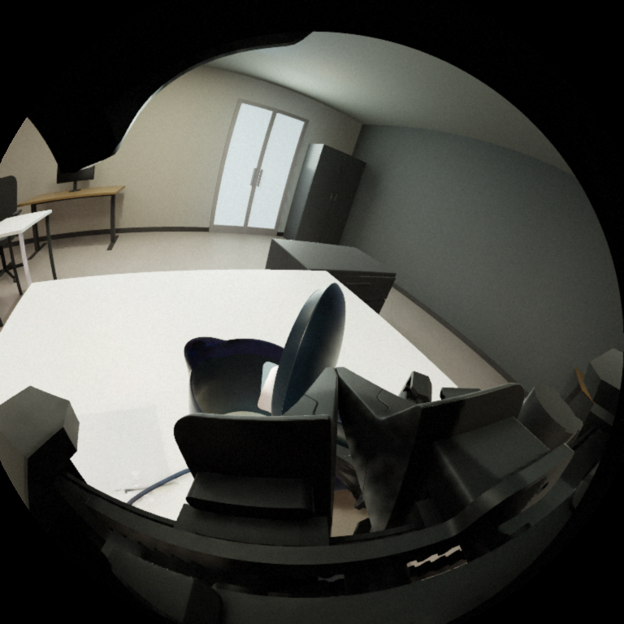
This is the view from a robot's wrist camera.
1. What is the direct line distance between the surface at [361, 302] and the surface at [376, 474] (metres)? Number only.
0.903
2. The surface at [137, 328] and the surface at [338, 487]: which is further from the camera?
surface at [137, 328]
3. With the surface at [325, 392] as zero, what's the depth of the surface at [361, 302] (metres)? Number only.
0.860
4. The surface at [165, 409] closer than 0.1 m to the lens? True or false?
false
5. Depth reading at the surface at [376, 474] (metres)? Number only.
0.053
6. How far does the camera sit from the surface at [80, 357] (metres)? Number only.
0.332
